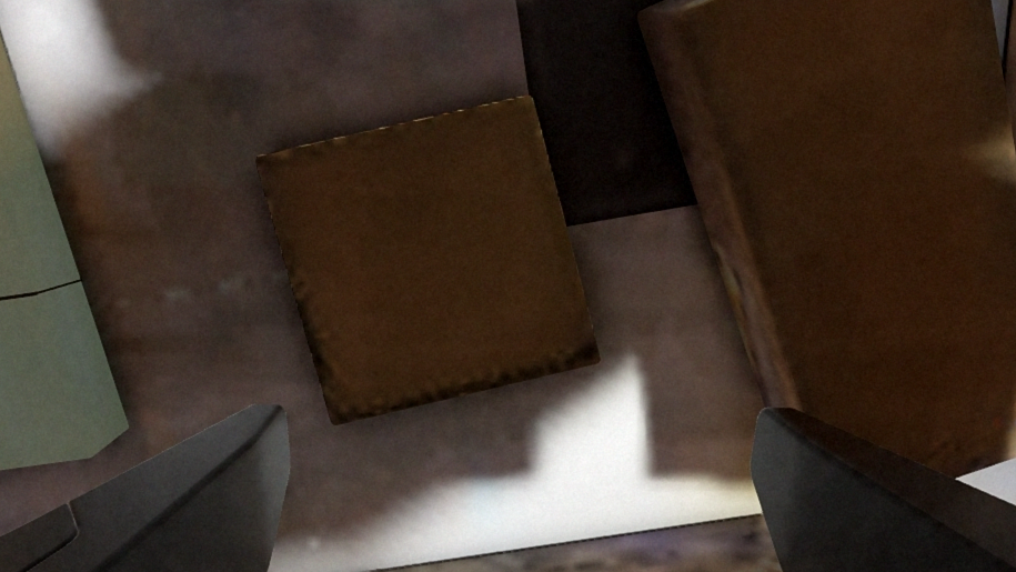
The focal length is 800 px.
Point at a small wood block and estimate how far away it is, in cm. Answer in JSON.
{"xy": [410, 312], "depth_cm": 12.9}
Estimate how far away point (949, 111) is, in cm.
11.9
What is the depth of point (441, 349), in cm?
13.1
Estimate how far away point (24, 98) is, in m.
0.133
